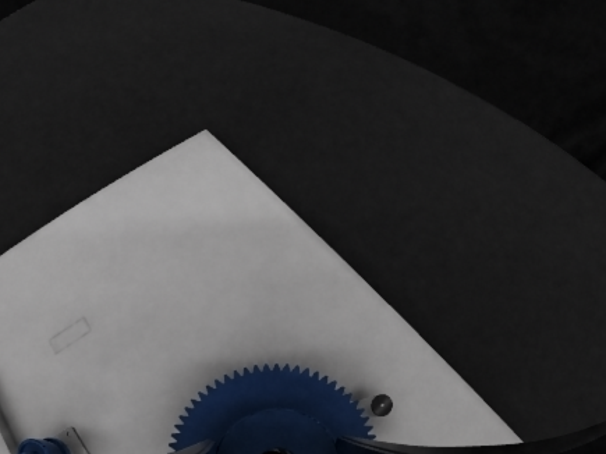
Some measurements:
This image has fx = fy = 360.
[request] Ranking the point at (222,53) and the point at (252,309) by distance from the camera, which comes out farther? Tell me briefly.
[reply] The point at (222,53) is further.
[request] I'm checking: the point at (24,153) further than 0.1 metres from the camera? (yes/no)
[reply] Yes.
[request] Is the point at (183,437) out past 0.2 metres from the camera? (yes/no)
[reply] No.
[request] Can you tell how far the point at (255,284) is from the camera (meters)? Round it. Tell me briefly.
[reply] Depth: 0.14 metres.
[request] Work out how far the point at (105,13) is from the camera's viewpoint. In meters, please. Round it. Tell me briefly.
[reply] 0.27 metres, roughly.
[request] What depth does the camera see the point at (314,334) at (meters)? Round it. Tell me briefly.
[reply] Roughly 0.14 metres.
